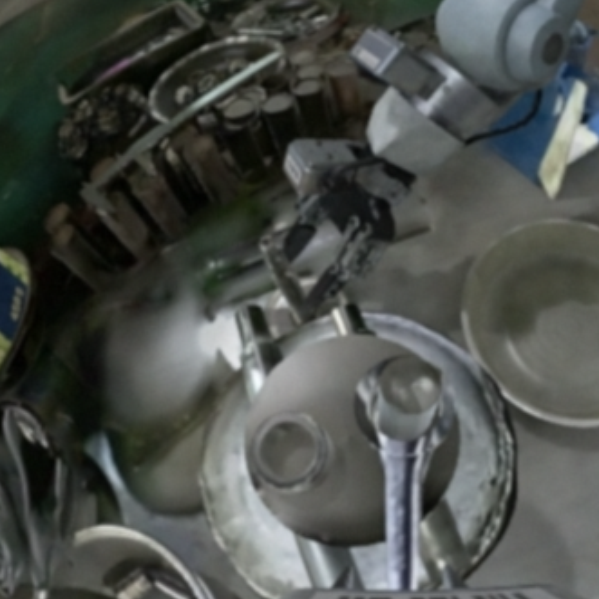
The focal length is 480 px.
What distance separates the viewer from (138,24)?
890 mm

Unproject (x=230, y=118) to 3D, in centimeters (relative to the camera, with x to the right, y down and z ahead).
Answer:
(-8.9, -22.1, 56.4)

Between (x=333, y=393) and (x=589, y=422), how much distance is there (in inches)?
10.90

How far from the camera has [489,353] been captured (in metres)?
0.44

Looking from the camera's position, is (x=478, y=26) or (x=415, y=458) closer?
(x=415, y=458)

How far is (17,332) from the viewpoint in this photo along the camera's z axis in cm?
52.7

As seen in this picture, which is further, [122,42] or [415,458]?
[122,42]

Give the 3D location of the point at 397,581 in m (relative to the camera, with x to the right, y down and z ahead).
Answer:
(0.035, 0.111, 0.165)

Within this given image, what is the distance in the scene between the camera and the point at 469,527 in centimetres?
20.2

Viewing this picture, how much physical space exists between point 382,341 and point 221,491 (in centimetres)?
11.8

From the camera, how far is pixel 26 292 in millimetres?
567

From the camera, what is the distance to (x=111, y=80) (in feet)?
2.56

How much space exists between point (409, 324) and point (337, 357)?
0.06 metres

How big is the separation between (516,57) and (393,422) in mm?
267

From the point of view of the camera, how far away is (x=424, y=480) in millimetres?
186

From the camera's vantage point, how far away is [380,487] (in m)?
0.19

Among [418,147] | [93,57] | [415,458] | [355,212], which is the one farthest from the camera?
[93,57]

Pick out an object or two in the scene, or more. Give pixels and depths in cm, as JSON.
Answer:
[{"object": "connecting rod", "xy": [404, 514], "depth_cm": 17.5}, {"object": "shallow round dish", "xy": [579, 297], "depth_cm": 45.1}]
